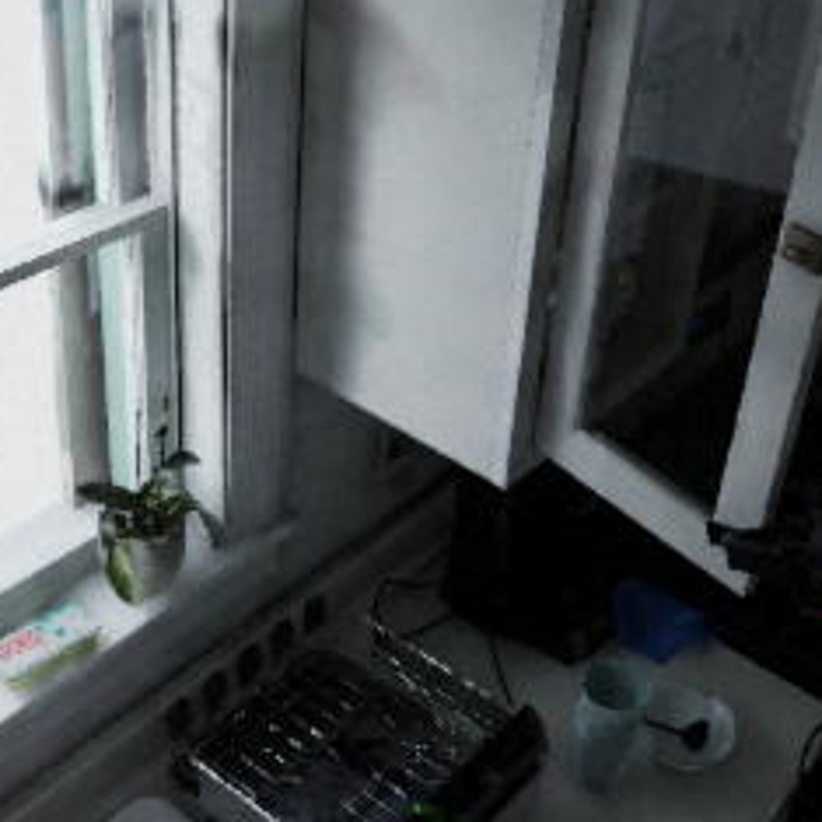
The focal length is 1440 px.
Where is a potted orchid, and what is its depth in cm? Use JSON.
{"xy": [138, 554], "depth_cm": 163.7}
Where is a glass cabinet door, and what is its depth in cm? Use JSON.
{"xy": [718, 222], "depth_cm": 131.6}
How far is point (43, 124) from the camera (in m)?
1.525
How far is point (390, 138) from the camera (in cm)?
150.7
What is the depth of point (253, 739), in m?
1.818
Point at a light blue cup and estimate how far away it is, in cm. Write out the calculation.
Position in the image: (603, 687)
Opposite edges: (581, 692), (650, 692)
Size in the image = 650 − 581 = 69 px
Physical size ≈ 8.7 cm
Depth = focal length × physical size ÷ size in the image = 1440 × 8.7 ÷ 69 = 181.6 cm
